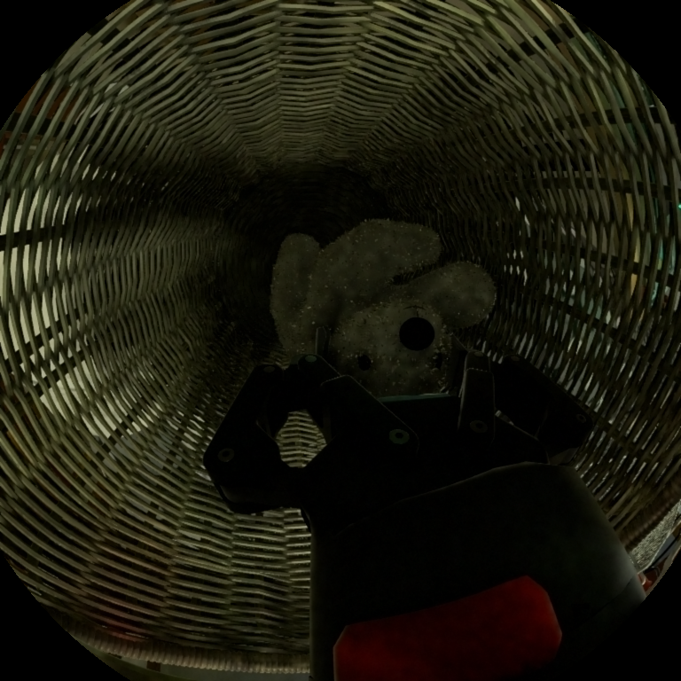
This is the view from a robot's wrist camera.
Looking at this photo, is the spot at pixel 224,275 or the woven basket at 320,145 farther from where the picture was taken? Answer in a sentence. It would be the spot at pixel 224,275.
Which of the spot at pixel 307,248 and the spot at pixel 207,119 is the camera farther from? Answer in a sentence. The spot at pixel 307,248 is the more distant one.
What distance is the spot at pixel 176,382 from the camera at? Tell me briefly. Roughly 6.3 inches.
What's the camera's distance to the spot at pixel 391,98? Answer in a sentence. It's about 3.7 inches away.
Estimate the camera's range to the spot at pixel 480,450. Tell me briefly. 2.7 inches from the camera.
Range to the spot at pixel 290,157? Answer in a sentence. I'd say 7.1 inches.
